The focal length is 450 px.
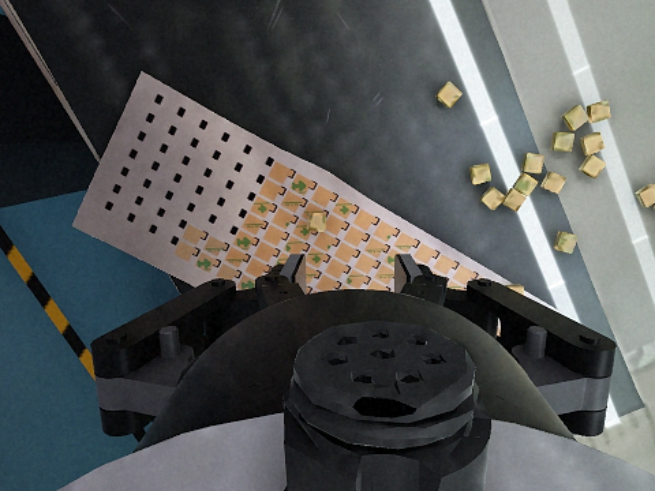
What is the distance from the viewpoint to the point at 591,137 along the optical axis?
258mm

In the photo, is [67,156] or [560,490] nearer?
[560,490]

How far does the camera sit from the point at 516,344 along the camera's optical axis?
0.134 m

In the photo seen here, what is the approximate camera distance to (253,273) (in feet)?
0.945

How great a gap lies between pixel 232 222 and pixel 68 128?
27.4 centimetres

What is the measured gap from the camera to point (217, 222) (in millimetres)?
281

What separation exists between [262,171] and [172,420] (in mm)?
228

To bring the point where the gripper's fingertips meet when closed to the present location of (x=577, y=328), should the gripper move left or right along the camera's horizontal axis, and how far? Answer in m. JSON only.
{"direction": "right", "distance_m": 0.058}

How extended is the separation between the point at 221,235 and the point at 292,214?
4.6 cm

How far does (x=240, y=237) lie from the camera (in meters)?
0.283

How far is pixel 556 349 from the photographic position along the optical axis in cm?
11.8

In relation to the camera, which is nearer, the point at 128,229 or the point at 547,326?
the point at 547,326

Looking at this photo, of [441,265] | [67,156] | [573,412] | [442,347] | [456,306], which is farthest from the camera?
[67,156]

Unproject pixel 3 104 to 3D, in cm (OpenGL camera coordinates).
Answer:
(-26.4, 11.5, -38.0)

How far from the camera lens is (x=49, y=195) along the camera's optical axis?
589 millimetres

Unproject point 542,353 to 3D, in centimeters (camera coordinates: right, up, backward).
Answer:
(5.9, -2.9, -12.1)

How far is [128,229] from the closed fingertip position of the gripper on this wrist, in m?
0.155

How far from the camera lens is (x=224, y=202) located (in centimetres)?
27.8

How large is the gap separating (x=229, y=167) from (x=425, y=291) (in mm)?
172

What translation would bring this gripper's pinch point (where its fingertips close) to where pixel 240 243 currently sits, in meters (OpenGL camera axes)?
(-0.064, 0.016, -0.076)

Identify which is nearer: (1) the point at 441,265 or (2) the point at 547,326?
(2) the point at 547,326

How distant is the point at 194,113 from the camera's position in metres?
0.267

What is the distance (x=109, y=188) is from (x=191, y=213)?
0.165 ft

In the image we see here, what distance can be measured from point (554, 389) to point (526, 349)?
1.6 cm

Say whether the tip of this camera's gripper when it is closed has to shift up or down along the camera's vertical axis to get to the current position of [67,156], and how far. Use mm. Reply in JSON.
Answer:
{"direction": "up", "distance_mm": 107}

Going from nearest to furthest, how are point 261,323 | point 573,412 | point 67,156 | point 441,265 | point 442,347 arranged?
point 442,347 < point 261,323 < point 573,412 < point 441,265 < point 67,156

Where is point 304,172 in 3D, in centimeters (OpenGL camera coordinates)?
(-1.3, 4.4, -27.2)
